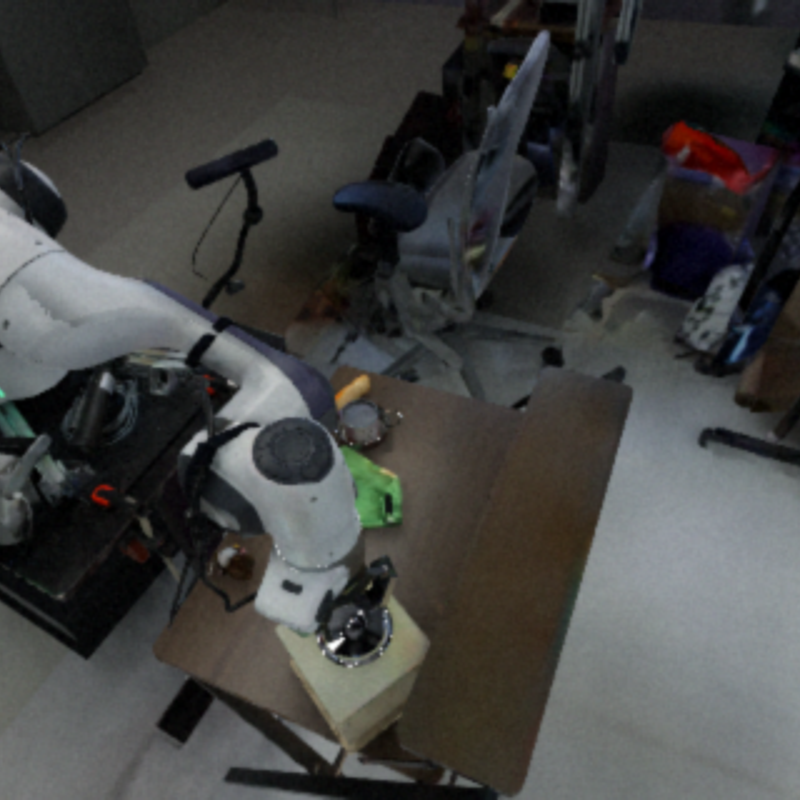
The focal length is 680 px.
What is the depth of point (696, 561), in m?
1.749
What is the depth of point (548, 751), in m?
1.488
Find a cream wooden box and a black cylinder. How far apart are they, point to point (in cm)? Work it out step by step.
Cream wooden box: at (381, 681), depth: about 81.7 cm
Black cylinder: at (96, 408), depth: about 115.3 cm
Difference across the image: about 57.8 cm
Depth difference = 115.3 - 81.7 = 33.6 cm
Total distance = sqrt(difference across the image^2 + depth difference^2) = sqrt(57.8^2 + 33.6^2) = 66.9 cm
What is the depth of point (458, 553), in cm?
104.7
